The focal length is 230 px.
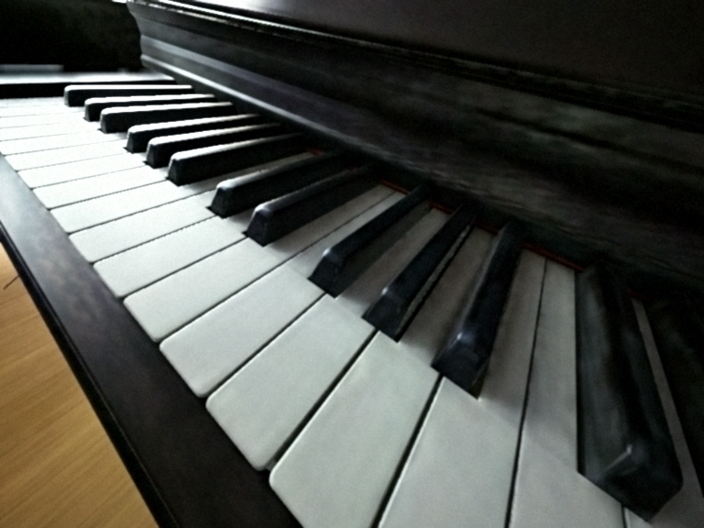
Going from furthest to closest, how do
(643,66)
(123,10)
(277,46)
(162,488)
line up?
1. (123,10)
2. (277,46)
3. (643,66)
4. (162,488)

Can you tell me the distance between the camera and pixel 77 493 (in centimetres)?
53.9

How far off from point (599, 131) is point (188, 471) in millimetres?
190

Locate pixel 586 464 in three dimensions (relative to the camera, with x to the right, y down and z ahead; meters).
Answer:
(0.062, 0.053, 0.061)

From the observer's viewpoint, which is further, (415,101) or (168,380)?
(415,101)

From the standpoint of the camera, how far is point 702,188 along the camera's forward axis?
9.1cm

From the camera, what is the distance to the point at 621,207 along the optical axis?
106 millimetres

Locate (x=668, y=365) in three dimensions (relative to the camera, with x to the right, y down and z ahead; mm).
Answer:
(118, 38, 86)

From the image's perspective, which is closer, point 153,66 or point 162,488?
point 162,488

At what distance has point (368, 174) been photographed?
149 millimetres

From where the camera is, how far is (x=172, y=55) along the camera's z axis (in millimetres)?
244

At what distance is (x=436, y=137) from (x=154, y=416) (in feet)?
0.58

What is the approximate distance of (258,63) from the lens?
189mm

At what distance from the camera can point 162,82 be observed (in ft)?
0.81

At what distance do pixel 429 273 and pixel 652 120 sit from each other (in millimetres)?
123

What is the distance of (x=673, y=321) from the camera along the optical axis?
0.10 meters

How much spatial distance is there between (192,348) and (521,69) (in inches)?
6.40
